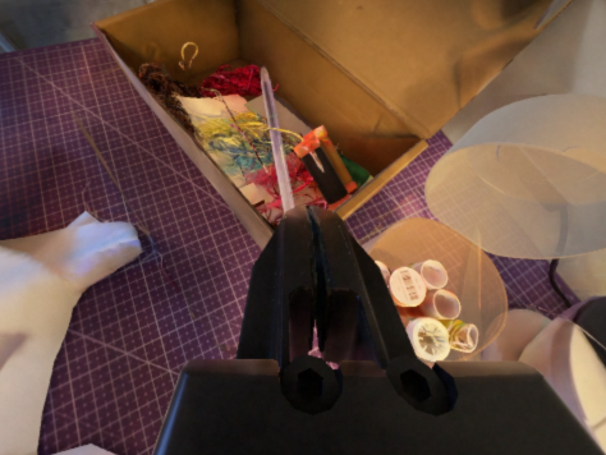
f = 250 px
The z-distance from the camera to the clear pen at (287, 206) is 16.4 centimetres.
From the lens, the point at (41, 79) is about 19.1 centimetres away.
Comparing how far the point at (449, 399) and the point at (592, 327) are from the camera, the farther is the point at (592, 327).
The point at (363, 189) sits 13.8 centimetres from the camera.
